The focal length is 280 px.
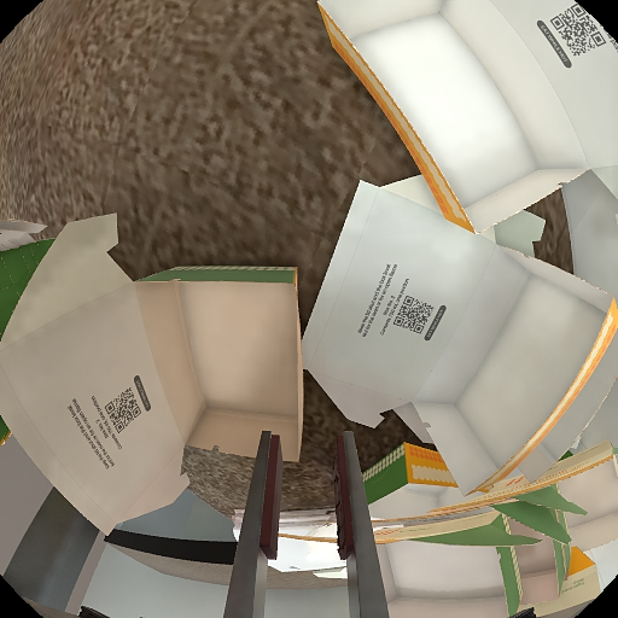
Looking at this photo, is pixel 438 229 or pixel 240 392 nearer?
pixel 438 229

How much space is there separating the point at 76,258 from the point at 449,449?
0.987 feet

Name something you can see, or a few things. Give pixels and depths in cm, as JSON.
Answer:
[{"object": "open box", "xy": [209, 357], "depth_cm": 25.4}]

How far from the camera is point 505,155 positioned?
0.507 feet

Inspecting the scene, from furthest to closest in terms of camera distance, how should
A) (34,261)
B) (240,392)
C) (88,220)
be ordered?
(240,392) > (34,261) > (88,220)

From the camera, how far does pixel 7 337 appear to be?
3.20 inches

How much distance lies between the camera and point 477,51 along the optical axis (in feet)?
0.401

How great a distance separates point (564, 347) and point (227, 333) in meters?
0.284

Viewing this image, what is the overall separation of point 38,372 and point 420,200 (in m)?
0.273

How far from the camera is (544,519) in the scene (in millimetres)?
102

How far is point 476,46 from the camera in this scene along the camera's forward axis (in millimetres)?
119

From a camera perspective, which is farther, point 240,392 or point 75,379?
point 240,392

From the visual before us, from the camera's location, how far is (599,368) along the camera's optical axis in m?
0.157

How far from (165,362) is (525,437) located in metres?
0.305

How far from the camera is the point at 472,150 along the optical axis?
15.8 centimetres

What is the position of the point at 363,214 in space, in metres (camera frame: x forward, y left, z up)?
(0.197, -0.041, 0.070)

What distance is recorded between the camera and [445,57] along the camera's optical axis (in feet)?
0.440

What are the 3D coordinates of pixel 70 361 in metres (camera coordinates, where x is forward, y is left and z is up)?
(0.123, 0.142, -0.031)
